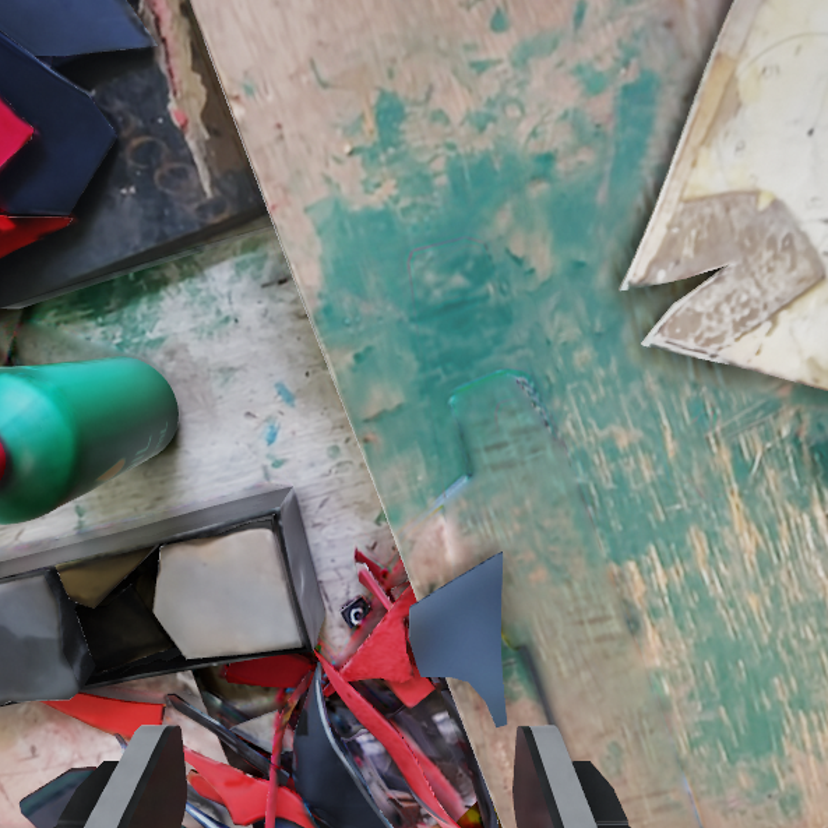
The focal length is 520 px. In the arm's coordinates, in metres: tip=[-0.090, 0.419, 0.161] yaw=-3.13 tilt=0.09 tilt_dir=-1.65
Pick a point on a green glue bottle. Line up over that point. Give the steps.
Green glue bottle: at (77, 439)
Where the gripper would land: (365, 490)
Offset right in the image ≈ -0.098 m
Offset up in the image ≈ 0.043 m
Image right, in the arm's axes = (cos(yaw), sin(yaw)) = (cos(-3.13), sin(-3.13)) = (-1.000, -0.012)
Image up, in the arm's axes = (-sin(yaw), cos(yaw)) = (0.012, -1.000)
Move = offset right × image right + offset up × image up = -0.098 × (-1.000, -0.012) + 0.043 × (0.012, -1.000) = (0.099, -0.042) m
Target = tip + move = (-0.090, 0.419) + (0.099, -0.042) = (0.009, 0.377) m
Distance to move = √(0.099² + (-0.042)²) = 0.108 m
Lined up to begin with (within 0.02 m)? 0.108 ≥ 0.02, so no
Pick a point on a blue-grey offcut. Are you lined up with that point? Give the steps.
Blue-grey offcut: at (472, 626)
Where the gripper would land: (365, 490)
Offset right in the image ≈ 0.044 m
Offset up in the image ≈ -0.038 m
Image right, in the arm's axes = (cos(yaw), sin(yaw)) = (cos(-3.13), sin(-3.13)) = (-1.000, -0.012)
Image up, in the arm's axes = (-sin(yaw), cos(yaw)) = (0.012, -1.000)
Move = offset right × image right + offset up × image up = 0.044 × (-1.000, -0.012) + (-0.038) × (0.012, -1.000) = (-0.044, 0.037) m
Target = tip + move = (-0.090, 0.419) + (-0.044, 0.037) = (-0.134, 0.456) m
Distance to move = √((-0.044)² + 0.037²) = 0.057 m
Lined up (within 0.02 m)? 0.057 ≥ 0.02, so no
